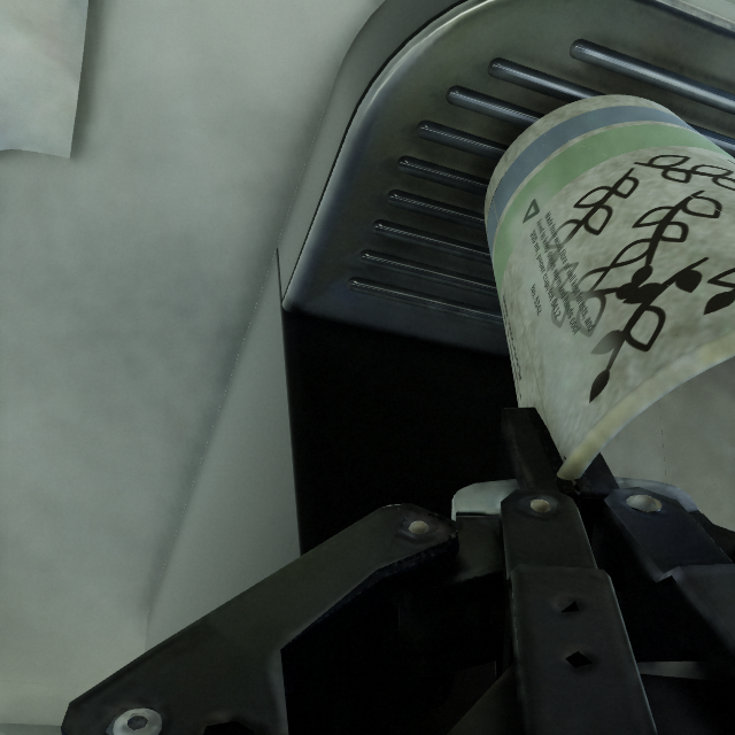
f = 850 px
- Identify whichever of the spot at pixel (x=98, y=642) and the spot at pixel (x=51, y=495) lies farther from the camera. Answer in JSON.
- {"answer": "spot at pixel (x=98, y=642)"}
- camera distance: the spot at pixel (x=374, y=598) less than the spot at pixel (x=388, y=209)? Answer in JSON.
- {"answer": true}
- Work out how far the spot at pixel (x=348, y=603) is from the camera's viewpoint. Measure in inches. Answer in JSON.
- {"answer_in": 4.1}
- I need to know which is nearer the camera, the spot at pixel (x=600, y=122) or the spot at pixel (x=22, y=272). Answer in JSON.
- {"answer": "spot at pixel (x=600, y=122)"}
